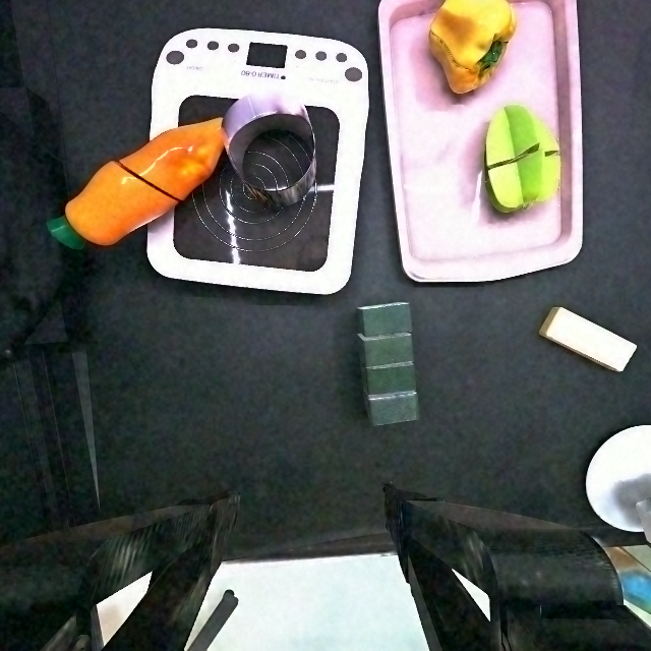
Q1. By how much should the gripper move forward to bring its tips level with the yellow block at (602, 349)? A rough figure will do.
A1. 13 cm.

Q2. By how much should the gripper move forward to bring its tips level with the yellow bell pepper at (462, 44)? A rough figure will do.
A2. 6 cm.

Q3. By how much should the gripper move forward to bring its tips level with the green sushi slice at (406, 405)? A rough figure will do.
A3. 10 cm.

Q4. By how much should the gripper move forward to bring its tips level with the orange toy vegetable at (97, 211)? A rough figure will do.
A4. 5 cm.

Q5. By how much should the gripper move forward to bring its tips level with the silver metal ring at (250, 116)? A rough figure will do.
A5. 1 cm.

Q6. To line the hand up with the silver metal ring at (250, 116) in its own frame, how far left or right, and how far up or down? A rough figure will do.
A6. Left: 3 cm, up: 17 cm.

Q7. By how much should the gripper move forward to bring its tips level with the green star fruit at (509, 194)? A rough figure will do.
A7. 9 cm.

